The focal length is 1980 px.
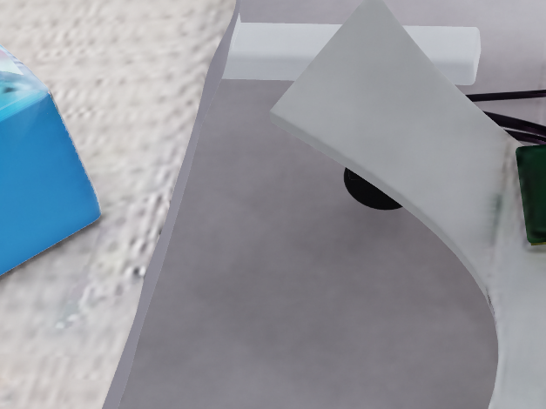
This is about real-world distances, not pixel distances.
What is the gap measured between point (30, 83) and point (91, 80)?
0.316 feet

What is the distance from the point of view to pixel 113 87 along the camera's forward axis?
26.27 inches

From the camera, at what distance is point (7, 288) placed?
60.2cm

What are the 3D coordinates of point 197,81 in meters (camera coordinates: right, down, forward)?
(-0.025, -0.041, 0.664)

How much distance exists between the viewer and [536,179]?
1500mm

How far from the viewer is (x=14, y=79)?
57.8 centimetres

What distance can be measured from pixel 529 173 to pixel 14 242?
94.8 cm

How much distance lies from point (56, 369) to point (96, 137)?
103mm

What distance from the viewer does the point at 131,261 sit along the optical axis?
60.4 cm

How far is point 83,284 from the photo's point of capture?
599 mm

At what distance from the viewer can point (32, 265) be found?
608mm

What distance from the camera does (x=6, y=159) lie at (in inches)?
22.74

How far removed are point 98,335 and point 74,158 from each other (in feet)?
0.178

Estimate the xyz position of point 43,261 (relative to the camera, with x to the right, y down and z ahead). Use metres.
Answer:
(-0.071, 0.018, 0.609)

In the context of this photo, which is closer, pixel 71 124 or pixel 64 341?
pixel 64 341

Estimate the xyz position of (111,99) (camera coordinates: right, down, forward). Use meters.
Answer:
(-0.054, -0.035, 0.663)

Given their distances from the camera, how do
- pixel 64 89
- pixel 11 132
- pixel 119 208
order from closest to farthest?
pixel 11 132 → pixel 119 208 → pixel 64 89

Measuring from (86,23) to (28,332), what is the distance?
14.9 centimetres

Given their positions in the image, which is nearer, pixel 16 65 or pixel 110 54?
pixel 16 65

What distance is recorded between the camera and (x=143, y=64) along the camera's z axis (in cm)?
67.4

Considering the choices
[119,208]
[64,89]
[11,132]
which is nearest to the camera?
[11,132]

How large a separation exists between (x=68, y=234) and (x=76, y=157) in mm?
29
